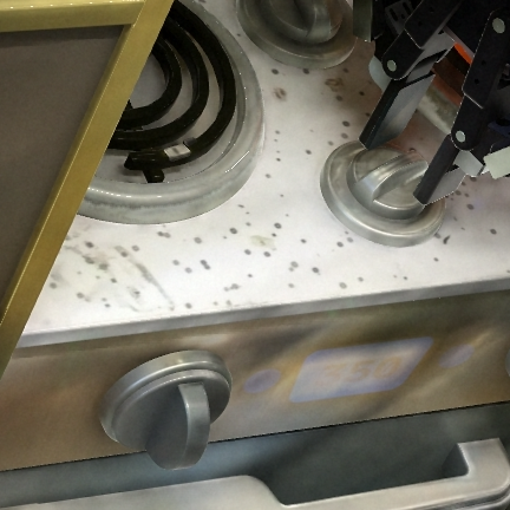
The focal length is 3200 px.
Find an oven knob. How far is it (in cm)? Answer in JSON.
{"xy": [164, 406], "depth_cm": 124.6}
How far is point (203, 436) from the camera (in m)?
1.238
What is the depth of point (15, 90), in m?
1.063
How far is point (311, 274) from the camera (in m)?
1.253
